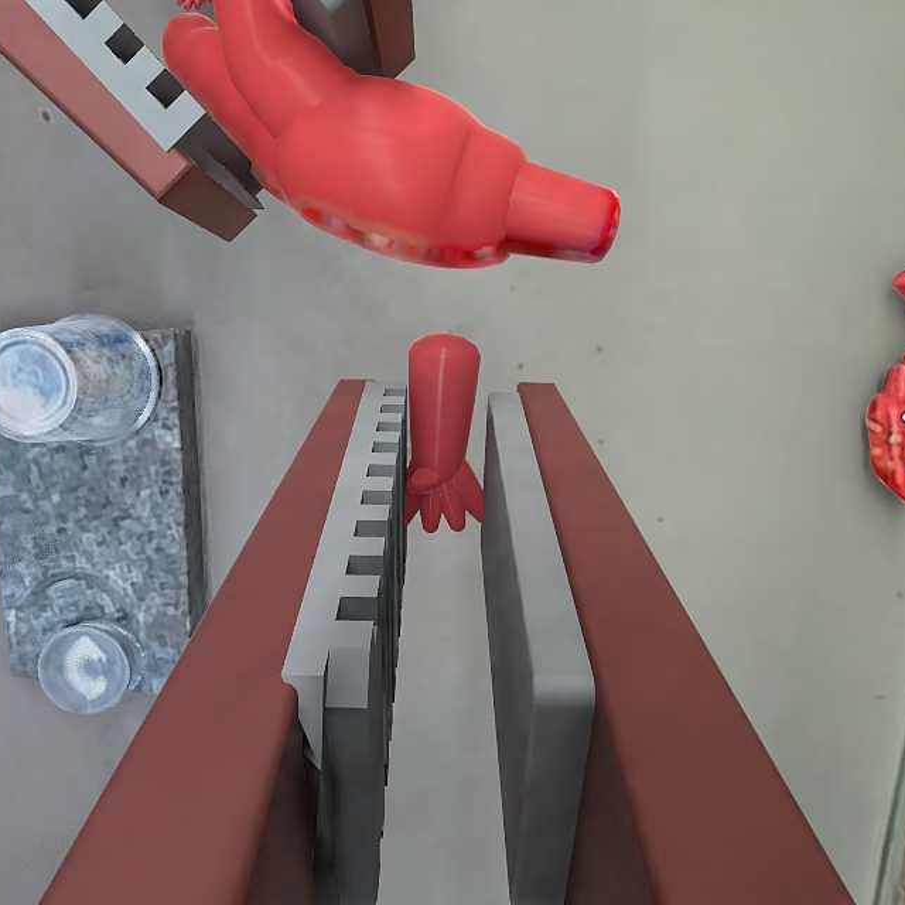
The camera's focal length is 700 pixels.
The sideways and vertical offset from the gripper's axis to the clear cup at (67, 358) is 93 mm to the left and 21 mm down.
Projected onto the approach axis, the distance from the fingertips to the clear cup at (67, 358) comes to 99 mm.
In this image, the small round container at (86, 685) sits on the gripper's left.
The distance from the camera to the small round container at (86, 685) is 212 mm.
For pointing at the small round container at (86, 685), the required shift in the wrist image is down.
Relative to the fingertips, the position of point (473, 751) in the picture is lower.
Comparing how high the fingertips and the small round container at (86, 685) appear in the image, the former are higher.
